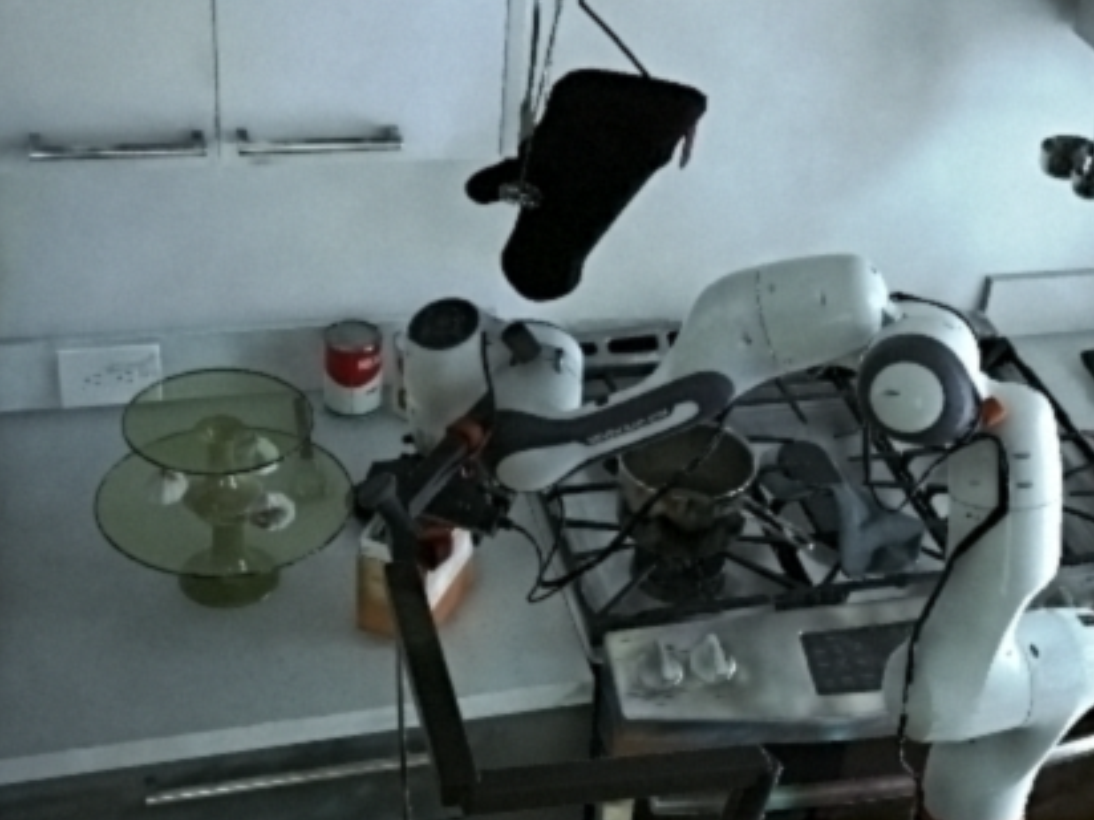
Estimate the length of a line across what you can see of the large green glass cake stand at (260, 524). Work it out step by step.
Physical size ≈ 26.1 cm
Edge pixels: (103, 534), (347, 519)
Size in the image = √((347 − 103)² + (534 − 519)²) = 244 px
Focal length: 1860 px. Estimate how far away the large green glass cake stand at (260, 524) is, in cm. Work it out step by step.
Depth = focal length × physical size / size in the image = 1860 × 26.1 / 244 = 199.0 cm
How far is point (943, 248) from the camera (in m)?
2.76
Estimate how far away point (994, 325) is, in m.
2.85
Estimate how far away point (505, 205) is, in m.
2.47
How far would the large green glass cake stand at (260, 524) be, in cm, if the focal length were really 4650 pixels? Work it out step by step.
Depth = focal length × physical size / size in the image = 4650 × 26.1 / 244 = 497.4 cm
